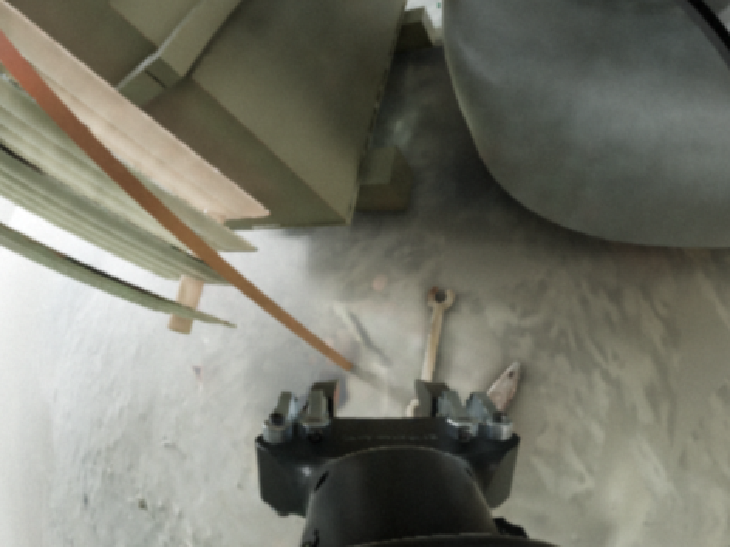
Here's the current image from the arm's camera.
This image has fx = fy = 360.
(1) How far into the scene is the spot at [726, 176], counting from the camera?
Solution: 178 millimeters
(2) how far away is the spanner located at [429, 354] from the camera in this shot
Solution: 450 millimeters
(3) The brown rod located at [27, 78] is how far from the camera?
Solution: 127 millimeters
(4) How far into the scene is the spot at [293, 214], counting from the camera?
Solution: 501 millimeters
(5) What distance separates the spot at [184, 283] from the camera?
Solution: 432 millimeters
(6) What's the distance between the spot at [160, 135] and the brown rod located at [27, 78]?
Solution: 178 millimeters
